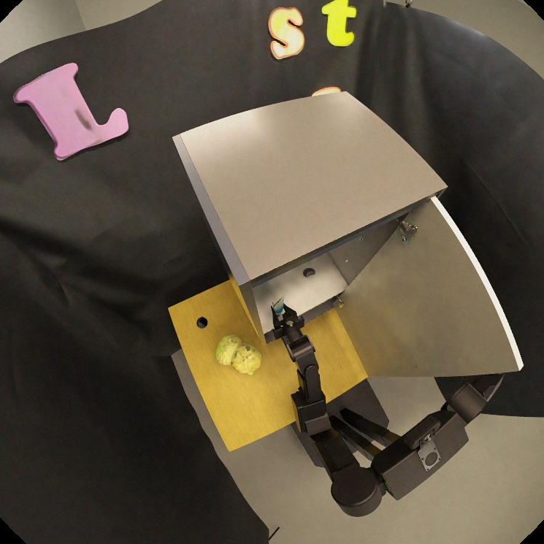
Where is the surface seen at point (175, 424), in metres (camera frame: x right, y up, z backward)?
(-0.591, -0.935, -1.285)

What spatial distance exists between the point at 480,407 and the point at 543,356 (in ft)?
2.765

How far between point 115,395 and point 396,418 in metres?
1.976

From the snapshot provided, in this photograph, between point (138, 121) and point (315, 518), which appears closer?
point (138, 121)

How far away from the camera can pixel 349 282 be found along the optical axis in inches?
36.23

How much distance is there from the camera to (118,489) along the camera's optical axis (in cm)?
55.2

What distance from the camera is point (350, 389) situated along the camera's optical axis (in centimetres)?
154.9

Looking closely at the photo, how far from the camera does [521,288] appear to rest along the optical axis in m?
0.782

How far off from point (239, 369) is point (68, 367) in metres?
0.735

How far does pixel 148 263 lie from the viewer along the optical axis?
1.124 m

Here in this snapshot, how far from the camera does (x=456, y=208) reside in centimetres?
104.8

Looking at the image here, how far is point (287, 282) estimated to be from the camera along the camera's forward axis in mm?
943

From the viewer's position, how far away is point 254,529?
3.712 feet

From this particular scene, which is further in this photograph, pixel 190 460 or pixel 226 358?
pixel 190 460

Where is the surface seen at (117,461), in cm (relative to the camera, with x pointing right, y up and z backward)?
(-59.9, -73.3, -65.9)

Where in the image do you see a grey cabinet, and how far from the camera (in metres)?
(349, 177), 0.359 metres

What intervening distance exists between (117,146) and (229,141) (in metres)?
0.549
